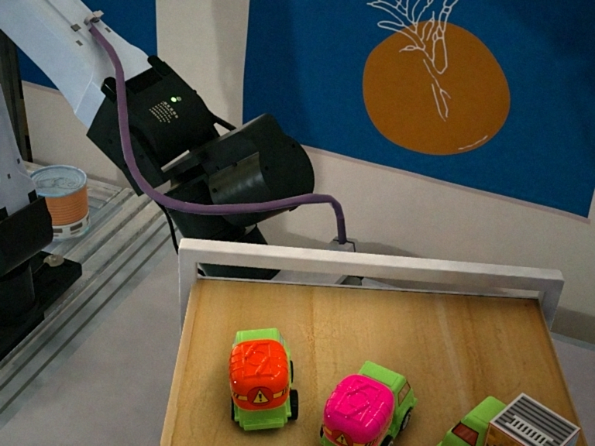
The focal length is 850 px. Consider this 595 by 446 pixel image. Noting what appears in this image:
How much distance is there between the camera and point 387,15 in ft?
3.118

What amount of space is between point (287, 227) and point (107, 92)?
543 millimetres

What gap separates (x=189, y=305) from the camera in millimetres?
458

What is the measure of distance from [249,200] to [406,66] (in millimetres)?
416

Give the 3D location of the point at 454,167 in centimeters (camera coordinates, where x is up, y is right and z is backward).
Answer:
(6.6, 18.8, -102.1)

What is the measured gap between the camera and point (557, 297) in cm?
47.3

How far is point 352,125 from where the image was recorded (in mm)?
1041

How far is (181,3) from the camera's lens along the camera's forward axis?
103.7 centimetres

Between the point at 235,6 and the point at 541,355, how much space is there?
0.687 metres

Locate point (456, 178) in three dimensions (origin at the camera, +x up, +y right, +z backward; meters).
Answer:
(0.054, 0.192, -1.028)

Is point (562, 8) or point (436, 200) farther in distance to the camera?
point (436, 200)

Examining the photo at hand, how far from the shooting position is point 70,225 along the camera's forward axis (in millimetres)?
1077

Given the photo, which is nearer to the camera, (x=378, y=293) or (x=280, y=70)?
(x=378, y=293)

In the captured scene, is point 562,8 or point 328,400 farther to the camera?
point 562,8

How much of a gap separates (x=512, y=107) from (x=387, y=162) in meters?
0.170

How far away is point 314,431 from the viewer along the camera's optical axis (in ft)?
1.277

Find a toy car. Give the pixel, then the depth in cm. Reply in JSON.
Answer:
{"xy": [271, 390], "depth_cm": 36.6}

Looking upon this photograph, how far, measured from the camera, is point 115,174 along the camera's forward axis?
1223 millimetres
